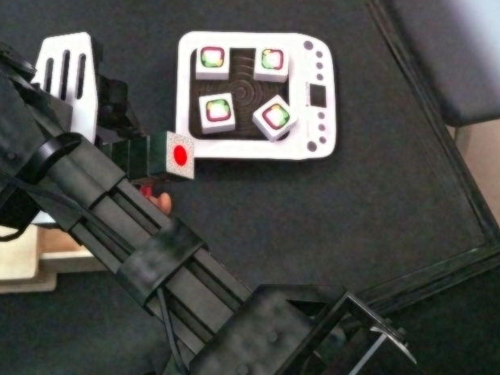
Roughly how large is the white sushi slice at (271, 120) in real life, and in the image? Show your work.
Actual size ≈ 4.1 cm
Edge pixels: (260, 130), (289, 106)
Apparent size = sqrt((289 - 260)^2 + (130 - 106)^2) = 38 px
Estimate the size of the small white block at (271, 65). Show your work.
Actual size ≈ 4.1 cm
Edge pixels: (270, 81), (273, 45)
Apparent size = sqrt((273 - 270)^2 + (81 - 45)^2) = 36 px
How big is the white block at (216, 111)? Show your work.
Actual size ≈ 4.1 cm
Edge pixels: (214, 94), (219, 131)
Apparent size = sqrt((219 - 214)^2 + (131 - 94)^2) = 37 px
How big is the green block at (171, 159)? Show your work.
Actual size ≈ 4.5 cm
Edge pixels: (171, 132), (171, 181)
Apparent size = 181 - 132 = 49 px
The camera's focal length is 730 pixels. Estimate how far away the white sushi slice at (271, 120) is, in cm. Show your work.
Distance from the camera = focal length * actual size / apparent size = 730 * 4.1 / 38 = 78.8 cm
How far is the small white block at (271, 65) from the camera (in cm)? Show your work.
Distance from the camera = focal length * actual size / apparent size = 730 * 4.1 / 36 = 83.1 cm
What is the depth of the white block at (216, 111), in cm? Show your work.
Distance from the camera = focal length * actual size / apparent size = 730 * 4.1 / 37 = 80.9 cm
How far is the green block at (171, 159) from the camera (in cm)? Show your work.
Distance from the camera = focal length * actual size / apparent size = 730 * 4.5 / 49 = 67.0 cm
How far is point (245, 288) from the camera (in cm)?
35.5
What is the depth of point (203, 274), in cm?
36.7
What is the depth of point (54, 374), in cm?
75.1
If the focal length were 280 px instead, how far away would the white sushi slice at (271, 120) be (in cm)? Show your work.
Distance from the camera = focal length * actual size / apparent size = 280 * 4.1 / 38 = 30.2 cm
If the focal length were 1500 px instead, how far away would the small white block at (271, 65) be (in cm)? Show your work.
Distance from the camera = focal length * actual size / apparent size = 1500 * 4.1 / 36 = 170.8 cm
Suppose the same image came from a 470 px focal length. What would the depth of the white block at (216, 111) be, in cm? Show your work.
Distance from the camera = focal length * actual size / apparent size = 470 * 4.1 / 37 = 52.1 cm
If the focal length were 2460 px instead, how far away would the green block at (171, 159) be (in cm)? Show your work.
Distance from the camera = focal length * actual size / apparent size = 2460 * 4.5 / 49 = 225.9 cm
